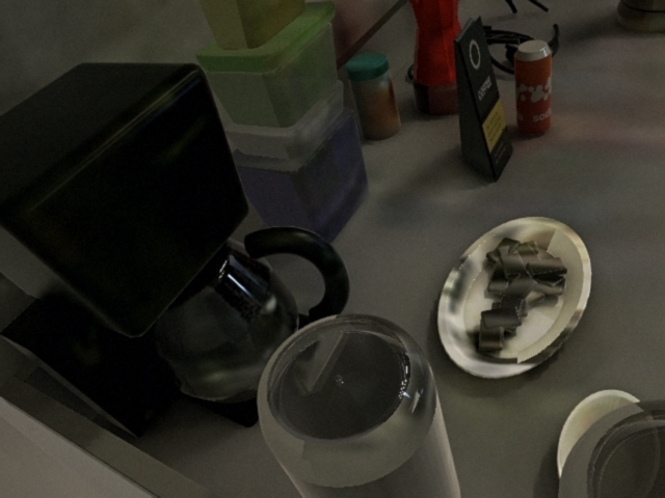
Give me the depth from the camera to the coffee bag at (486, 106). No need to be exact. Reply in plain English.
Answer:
Seen from the camera, the coffee bag at (486, 106) lies at a depth of 68 cm.
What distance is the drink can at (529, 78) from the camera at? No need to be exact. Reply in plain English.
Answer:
The distance between the camera and the drink can at (529, 78) comes out to 71 cm.
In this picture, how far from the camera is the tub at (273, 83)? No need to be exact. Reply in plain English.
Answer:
From where the picture was taken, the tub at (273, 83) is about 57 cm away.
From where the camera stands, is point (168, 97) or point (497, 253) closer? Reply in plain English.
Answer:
From the camera's viewpoint, the closer of point (168, 97) and point (497, 253) is point (168, 97).
